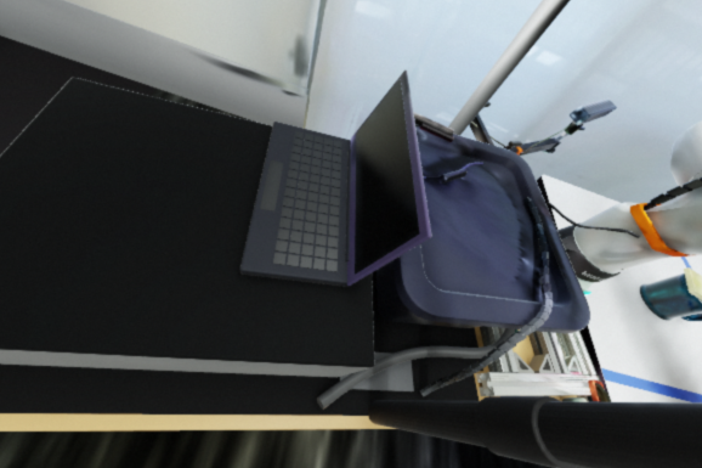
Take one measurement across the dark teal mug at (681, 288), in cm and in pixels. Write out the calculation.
Physical size ≈ 11.0 cm
Endpoints: (681, 273), (681, 317)
Apparent size = 317 - 273 = 44 px
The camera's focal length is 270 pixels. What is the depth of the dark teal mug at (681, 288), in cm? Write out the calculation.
Distance = focal length * physical size / apparent size = 270 * 11.0 / 44 = 67.5 cm
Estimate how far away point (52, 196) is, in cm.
31.3
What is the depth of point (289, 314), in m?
0.325
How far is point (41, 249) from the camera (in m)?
0.285
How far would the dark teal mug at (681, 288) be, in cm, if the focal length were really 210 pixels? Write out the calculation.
Distance = focal length * physical size / apparent size = 210 * 11.0 / 44 = 52.5 cm
